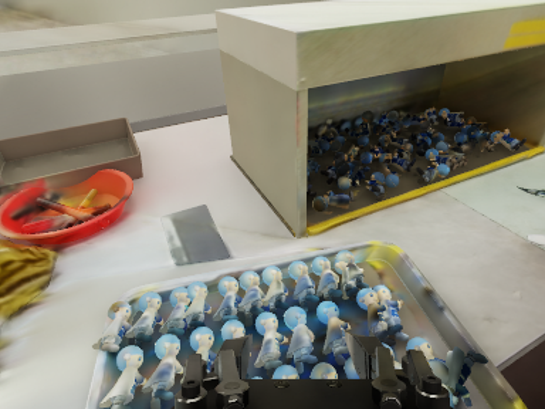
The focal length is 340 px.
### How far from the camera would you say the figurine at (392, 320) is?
~34.9 centimeters

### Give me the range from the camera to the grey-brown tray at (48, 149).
~78.0 centimeters

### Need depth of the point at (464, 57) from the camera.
~46.5 centimeters

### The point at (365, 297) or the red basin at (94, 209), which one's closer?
the point at (365, 297)

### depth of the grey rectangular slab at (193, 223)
~54.5 centimeters

